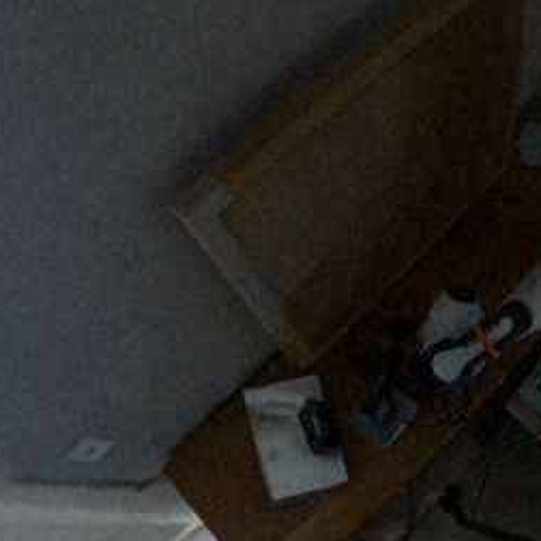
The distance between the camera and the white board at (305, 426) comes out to 1269 millimeters.
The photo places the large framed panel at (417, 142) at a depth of 978 millimeters.
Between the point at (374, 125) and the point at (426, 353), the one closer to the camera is the point at (374, 125).
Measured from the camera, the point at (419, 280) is 1400 millimeters away.
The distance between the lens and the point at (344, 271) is 1121 millimeters.
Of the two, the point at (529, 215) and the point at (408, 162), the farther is the point at (529, 215).
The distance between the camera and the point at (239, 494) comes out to 1252 millimeters.
